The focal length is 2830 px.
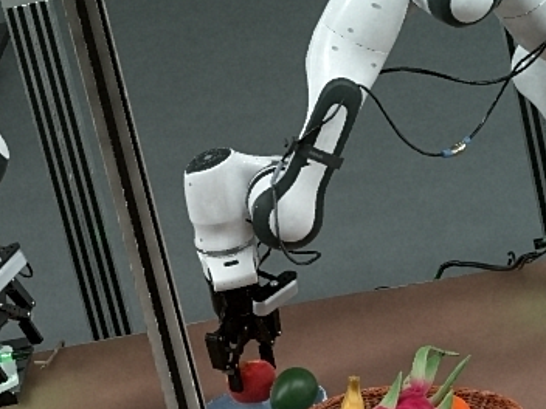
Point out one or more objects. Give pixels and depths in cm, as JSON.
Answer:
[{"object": "green avocado", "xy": [290, 392], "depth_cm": 412.7}]

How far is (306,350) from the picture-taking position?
4411mm

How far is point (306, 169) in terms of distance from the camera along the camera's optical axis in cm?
397.4

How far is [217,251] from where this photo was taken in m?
4.073

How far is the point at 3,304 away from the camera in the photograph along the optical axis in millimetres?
3984

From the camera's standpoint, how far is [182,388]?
3356 mm

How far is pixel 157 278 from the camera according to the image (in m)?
3.303

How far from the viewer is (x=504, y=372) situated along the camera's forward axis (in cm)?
418.1

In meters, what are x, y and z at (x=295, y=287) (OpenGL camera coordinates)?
(0.033, -0.120, -4.107)

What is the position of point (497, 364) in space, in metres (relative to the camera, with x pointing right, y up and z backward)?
(0.332, -0.238, -4.212)

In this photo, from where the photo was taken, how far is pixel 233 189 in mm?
4049
